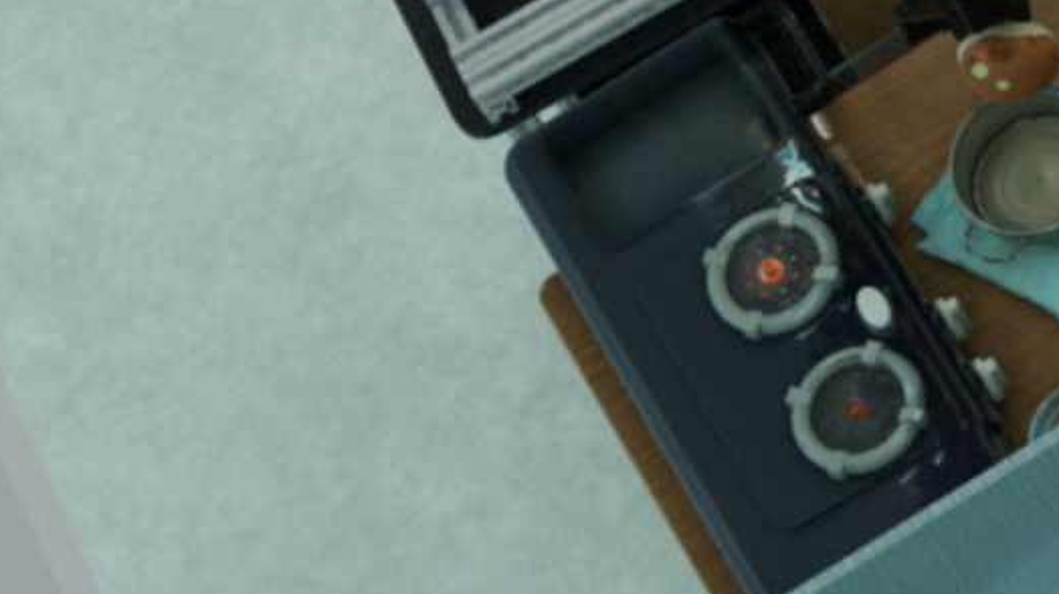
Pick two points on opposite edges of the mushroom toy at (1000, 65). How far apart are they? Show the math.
Real size ~ 5.6 cm
Opposite edges: (968, 80), (1056, 41)
Size in the image = sqrt((1056 - 968)**2 + (80 - 41)**2) = 96 px
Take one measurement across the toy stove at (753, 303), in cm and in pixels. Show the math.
Real size ~ 18.4 cm
Opposite edges: (622, 380), (893, 223)
Size in the image = sqrt((893 - 622)**2 + (380 - 223)**2) = 313 px
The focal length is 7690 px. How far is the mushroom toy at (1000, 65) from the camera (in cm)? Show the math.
Distance = focal length * real size / size in the image = 7690 * 5.6 / 96 = 448.6 cm
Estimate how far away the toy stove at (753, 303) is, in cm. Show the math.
Distance = focal length * real size / size in the image = 7690 * 18.4 / 313 = 452.1 cm
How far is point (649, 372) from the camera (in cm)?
450.2
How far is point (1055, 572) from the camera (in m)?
4.27
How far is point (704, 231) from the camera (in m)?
4.53
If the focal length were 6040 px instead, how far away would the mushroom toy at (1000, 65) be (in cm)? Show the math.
Distance = focal length * real size / size in the image = 6040 * 5.6 / 96 = 352.3 cm
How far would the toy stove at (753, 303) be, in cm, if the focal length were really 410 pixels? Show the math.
Distance = focal length * real size / size in the image = 410 * 18.4 / 313 = 24.1 cm
